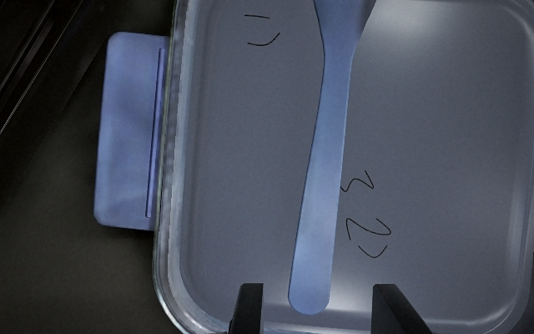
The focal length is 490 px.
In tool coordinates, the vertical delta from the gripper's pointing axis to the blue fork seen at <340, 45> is 0.085 m up.
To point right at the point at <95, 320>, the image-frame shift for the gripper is down.
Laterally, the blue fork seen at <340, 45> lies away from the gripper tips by 0.015 m to the right.
